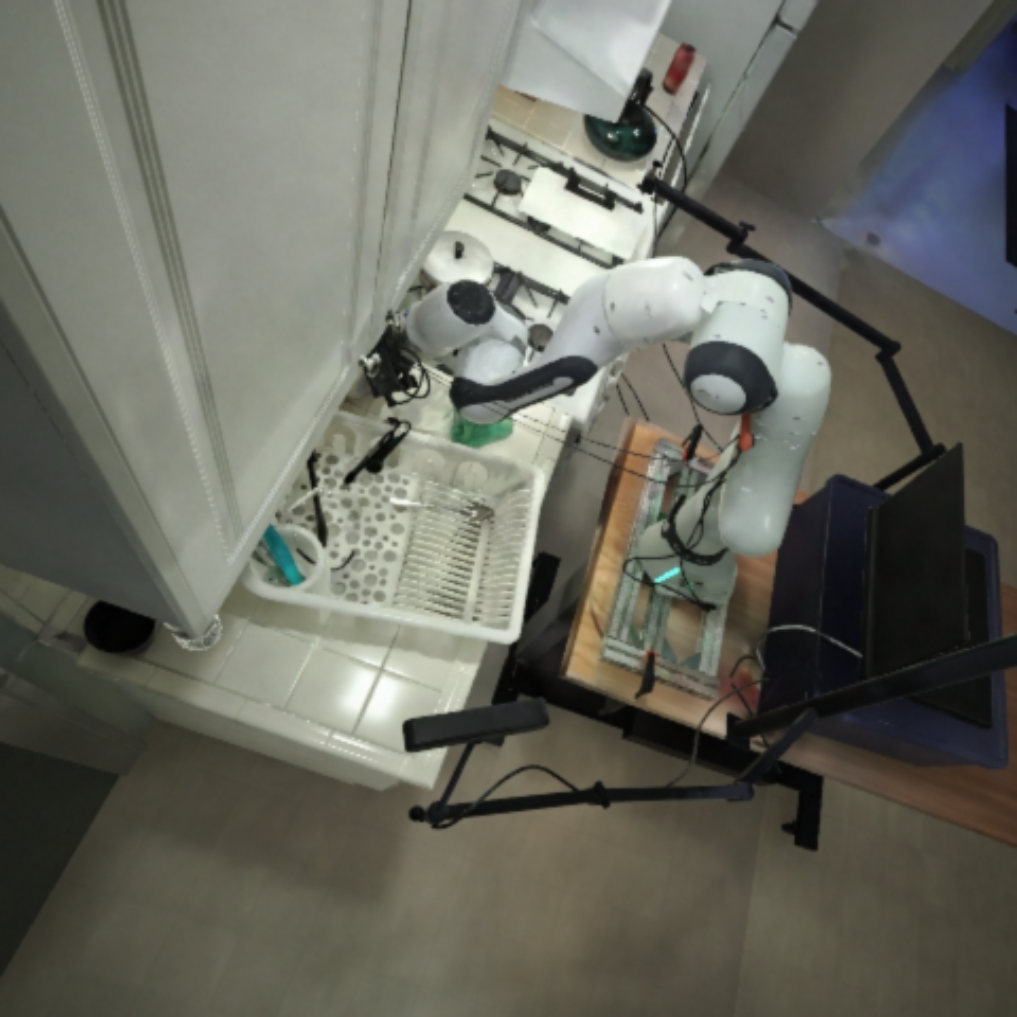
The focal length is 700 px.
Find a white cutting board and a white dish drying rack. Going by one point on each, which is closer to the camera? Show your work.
White cutting board: pixel (577, 204), depth ~ 171.5 cm
White dish drying rack: pixel (433, 530), depth ~ 124.5 cm
Comparison: 124.5 < 171.5
Closer: white dish drying rack
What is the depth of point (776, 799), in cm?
229.2
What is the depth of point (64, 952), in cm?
156.0
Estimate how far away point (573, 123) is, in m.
1.866
